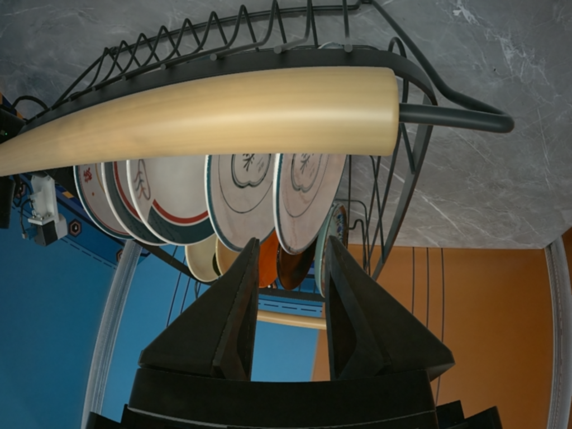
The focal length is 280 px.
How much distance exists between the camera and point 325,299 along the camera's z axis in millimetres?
121

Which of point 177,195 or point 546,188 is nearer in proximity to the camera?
point 177,195

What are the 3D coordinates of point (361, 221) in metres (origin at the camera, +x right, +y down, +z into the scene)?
(0.139, 0.013, 0.494)

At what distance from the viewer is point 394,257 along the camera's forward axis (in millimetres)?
605

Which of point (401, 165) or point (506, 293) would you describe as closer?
point (401, 165)

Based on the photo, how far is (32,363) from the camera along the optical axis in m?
0.39

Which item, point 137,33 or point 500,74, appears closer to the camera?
point 500,74

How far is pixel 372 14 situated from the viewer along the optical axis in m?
0.18

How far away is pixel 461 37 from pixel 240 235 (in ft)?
0.89

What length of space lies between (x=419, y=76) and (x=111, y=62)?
338 mm

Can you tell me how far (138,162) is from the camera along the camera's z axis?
0.18 meters

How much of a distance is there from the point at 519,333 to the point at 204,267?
0.71 m

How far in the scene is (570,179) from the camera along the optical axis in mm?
266

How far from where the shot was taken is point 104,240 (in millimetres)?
676

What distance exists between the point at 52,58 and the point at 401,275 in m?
0.77

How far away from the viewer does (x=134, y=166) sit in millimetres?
172

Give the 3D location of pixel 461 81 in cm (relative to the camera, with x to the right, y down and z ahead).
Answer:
(17.6, -13.4, 21.4)
